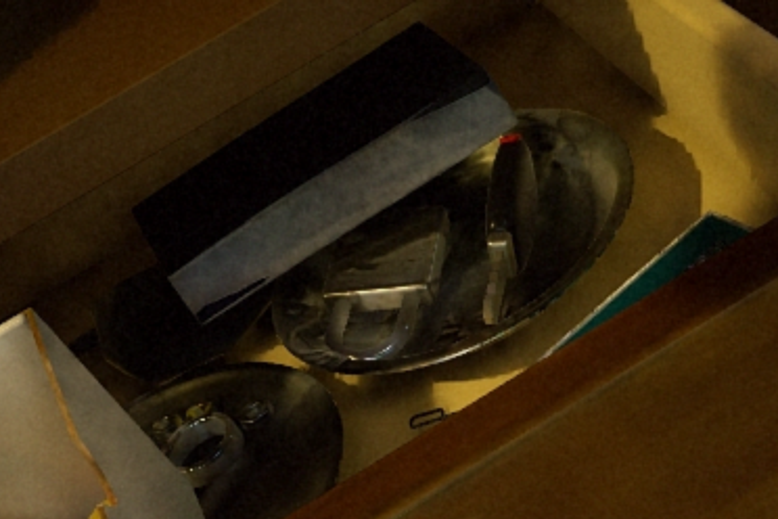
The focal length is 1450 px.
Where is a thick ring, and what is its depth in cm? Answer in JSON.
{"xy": [226, 450], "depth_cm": 45.0}
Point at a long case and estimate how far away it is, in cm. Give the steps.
Pixel: (413, 88)
Edges: (163, 268), (480, 64)
Span in the image = √((480 - 163)² + (268 - 64)²) = 377 px
True span ≈ 12.5 cm
Distance = focal length × true span / span in the image = 1450 × 12.5 / 377 = 48.1 cm
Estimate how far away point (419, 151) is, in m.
0.484
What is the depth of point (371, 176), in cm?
48.2
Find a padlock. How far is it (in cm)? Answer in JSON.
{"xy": [373, 252], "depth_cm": 48.2}
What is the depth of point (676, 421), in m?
0.262
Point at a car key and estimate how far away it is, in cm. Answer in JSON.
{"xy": [507, 231], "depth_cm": 43.8}
